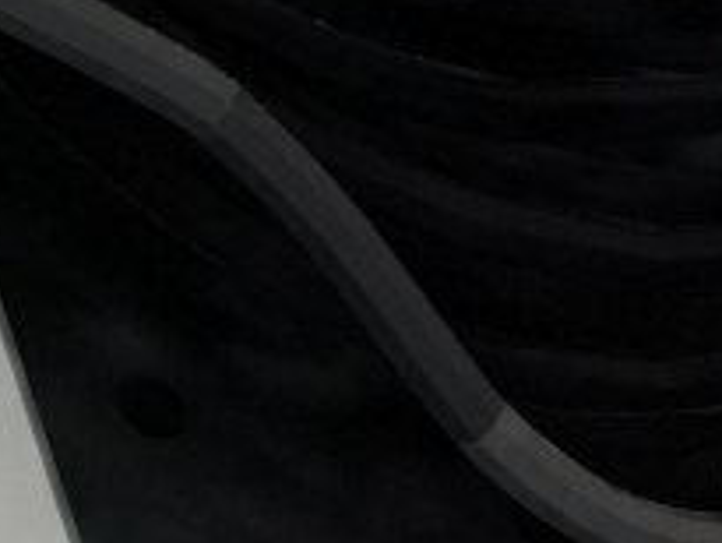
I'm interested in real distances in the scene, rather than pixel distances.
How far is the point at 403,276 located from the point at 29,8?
0.038 meters

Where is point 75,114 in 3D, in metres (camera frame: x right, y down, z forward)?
(-0.023, -0.013, 0.350)

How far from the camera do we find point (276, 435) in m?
0.361

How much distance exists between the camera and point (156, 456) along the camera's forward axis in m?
0.355

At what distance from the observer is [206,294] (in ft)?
1.202

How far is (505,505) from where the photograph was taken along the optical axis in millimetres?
367

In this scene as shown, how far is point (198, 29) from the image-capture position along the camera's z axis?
1.132ft

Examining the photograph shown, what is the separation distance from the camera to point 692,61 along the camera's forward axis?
14.35 inches

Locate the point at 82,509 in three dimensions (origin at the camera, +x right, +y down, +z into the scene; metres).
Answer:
(-0.023, 0.019, 0.350)

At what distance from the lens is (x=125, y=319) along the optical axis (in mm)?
362

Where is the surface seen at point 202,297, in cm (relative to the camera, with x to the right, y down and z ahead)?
(-1.3, 0.2, 36.6)

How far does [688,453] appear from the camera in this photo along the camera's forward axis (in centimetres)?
36.2

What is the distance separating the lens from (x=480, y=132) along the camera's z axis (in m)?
0.343
